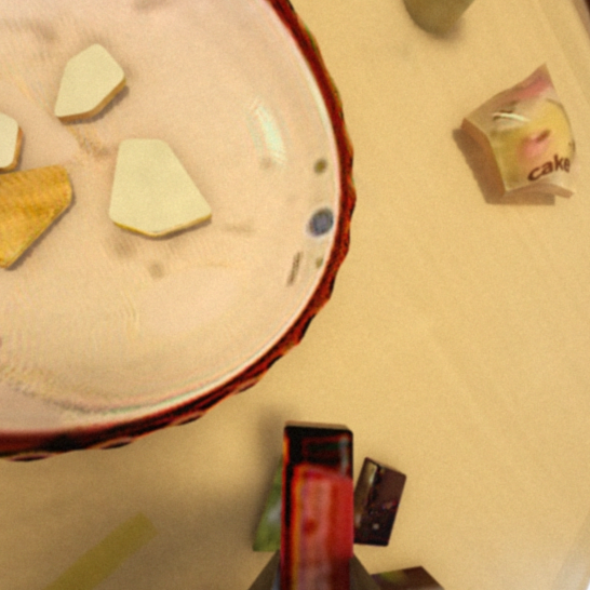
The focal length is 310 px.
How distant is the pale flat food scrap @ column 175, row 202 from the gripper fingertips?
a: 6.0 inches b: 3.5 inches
a
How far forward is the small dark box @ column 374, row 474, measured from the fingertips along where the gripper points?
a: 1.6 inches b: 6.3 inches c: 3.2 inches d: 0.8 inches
c
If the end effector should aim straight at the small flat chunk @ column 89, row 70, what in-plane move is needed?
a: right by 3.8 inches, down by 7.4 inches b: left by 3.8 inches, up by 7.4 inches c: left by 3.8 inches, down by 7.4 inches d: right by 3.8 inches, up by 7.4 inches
b
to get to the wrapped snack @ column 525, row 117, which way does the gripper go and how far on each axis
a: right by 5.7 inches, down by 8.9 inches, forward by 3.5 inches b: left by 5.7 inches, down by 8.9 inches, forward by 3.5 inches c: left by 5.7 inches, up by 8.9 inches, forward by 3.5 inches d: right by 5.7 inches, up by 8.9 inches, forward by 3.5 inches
d
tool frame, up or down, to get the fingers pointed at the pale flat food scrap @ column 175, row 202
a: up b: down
a
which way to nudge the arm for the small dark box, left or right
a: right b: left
a
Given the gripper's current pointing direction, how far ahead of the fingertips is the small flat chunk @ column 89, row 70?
0.4 inches
